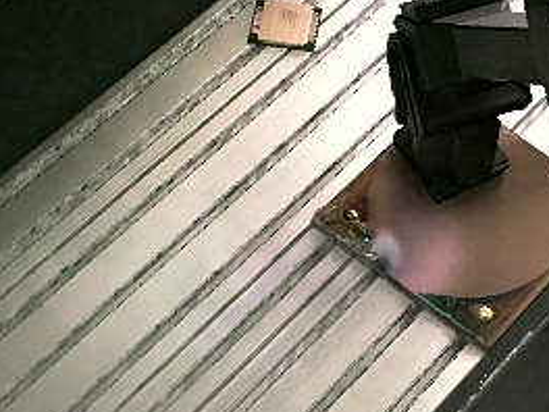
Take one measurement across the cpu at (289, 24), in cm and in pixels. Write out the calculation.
Real size ≈ 5.2 cm
Edge pixels: (252, 20), (318, 28)
Size in pixels = √((318 - 252)² + (28 - 20)²) = 66 px
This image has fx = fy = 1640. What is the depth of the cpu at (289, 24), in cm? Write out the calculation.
Distance from the camera = focal length · real size / size in pixels = 1640 · 5.2 / 66 = 129.2 cm
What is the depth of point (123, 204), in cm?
116.8
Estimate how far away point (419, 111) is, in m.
1.099
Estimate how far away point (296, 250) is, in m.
1.155
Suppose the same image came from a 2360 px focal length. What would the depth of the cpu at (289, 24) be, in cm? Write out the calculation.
Distance from the camera = focal length · real size / size in pixels = 2360 · 5.2 / 66 = 185.9 cm
